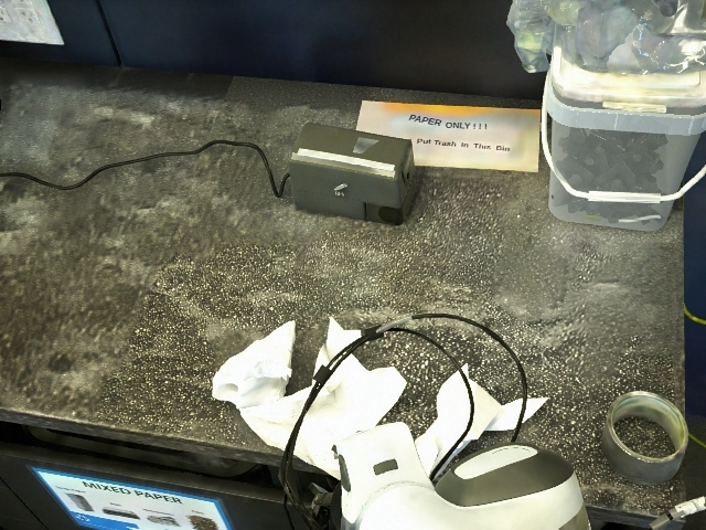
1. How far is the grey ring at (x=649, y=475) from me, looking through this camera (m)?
Approx. 0.96 meters.
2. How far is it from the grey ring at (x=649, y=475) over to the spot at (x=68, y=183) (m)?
Approx. 0.89 meters.
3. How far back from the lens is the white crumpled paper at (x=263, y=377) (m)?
Approx. 1.04 meters.
